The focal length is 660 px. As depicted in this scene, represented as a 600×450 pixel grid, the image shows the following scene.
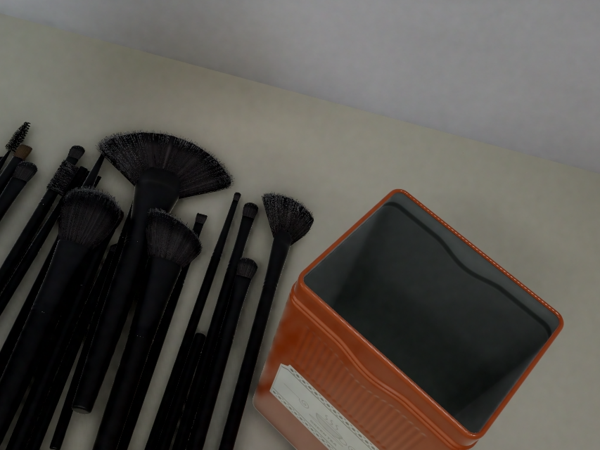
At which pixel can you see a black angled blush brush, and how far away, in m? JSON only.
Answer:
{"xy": [174, 242], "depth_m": 0.371}

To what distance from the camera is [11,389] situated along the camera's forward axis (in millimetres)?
318

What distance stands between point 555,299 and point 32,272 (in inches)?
12.47

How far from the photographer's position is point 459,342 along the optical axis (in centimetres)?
29.9

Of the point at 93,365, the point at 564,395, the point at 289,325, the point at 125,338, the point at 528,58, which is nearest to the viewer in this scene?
the point at 289,325

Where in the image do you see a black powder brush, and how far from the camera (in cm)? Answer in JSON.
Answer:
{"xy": [76, 223], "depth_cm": 36.8}

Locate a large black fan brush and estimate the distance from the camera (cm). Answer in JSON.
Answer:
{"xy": [147, 167], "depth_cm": 40.6}

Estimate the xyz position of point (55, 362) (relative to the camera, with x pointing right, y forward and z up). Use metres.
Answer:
(-0.126, 0.334, -0.071)

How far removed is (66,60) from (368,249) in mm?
277

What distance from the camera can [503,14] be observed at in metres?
0.393

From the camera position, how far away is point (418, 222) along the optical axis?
0.880 feet

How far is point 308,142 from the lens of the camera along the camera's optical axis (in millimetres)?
452

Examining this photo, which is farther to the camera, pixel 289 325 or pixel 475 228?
pixel 475 228

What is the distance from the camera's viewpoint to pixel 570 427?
1.221ft

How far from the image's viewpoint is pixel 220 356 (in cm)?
35.0

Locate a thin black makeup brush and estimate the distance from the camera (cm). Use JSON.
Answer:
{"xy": [162, 408], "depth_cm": 33.3}

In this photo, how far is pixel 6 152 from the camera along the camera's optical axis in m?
0.406

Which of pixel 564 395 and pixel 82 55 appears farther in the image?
pixel 82 55

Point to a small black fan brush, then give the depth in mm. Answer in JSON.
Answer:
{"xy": [286, 226], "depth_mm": 405}

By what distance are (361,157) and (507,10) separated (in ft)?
0.425

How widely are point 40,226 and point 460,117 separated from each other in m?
0.289

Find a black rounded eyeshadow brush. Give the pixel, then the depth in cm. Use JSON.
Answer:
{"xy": [8, 199], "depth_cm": 38.0}

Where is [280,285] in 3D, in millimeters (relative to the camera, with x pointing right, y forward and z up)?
(-12, 389, -36)
